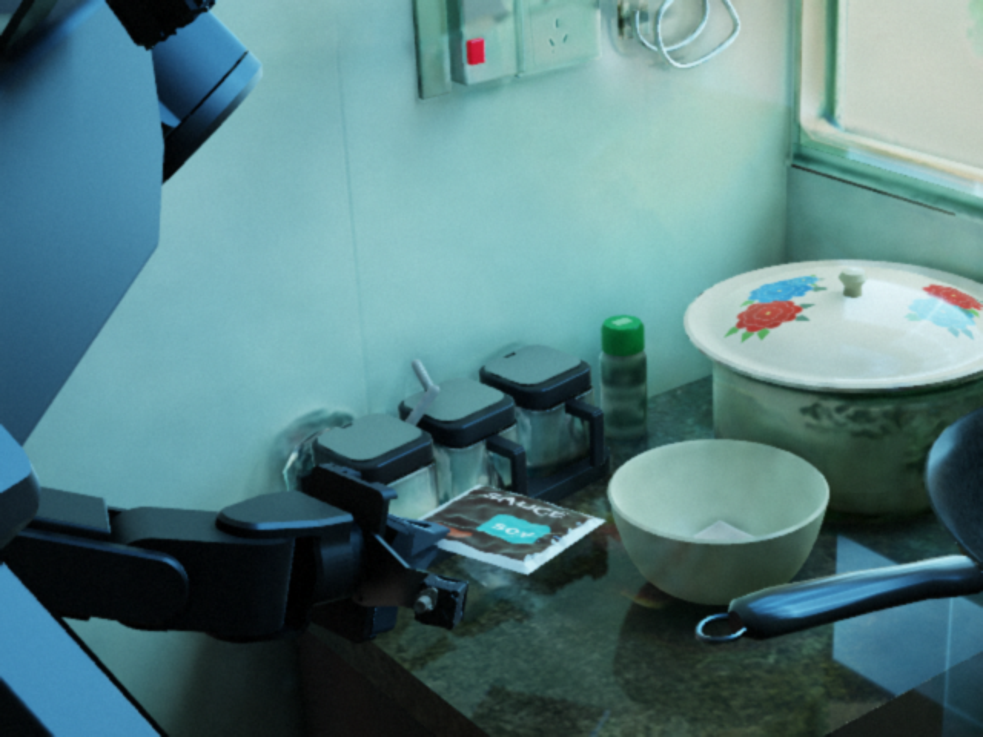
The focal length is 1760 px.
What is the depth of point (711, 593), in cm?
124.7
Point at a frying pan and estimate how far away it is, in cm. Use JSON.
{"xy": [956, 510], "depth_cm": 109.2}
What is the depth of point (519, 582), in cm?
132.9
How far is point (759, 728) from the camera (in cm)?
114.5
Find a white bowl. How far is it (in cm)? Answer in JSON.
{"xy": [759, 490], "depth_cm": 134.9}
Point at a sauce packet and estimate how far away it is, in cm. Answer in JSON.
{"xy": [496, 533], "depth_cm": 119.7}
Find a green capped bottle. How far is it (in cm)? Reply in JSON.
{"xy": [615, 380], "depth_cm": 151.7}
